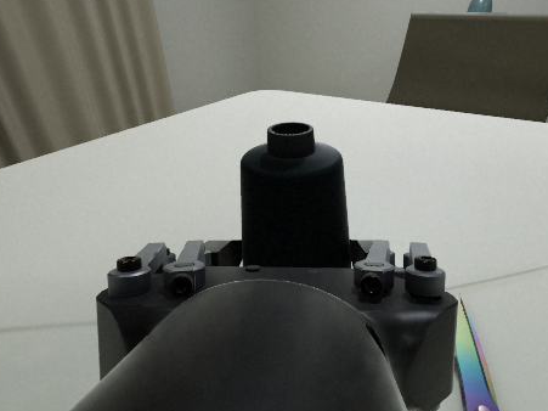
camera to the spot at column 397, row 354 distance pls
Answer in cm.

6.5 cm

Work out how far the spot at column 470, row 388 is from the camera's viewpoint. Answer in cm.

18.7 cm

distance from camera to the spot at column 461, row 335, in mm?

219 mm

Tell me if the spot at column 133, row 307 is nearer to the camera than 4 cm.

no

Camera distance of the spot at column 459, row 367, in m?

0.199 m

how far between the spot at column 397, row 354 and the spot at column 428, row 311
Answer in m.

0.014 m

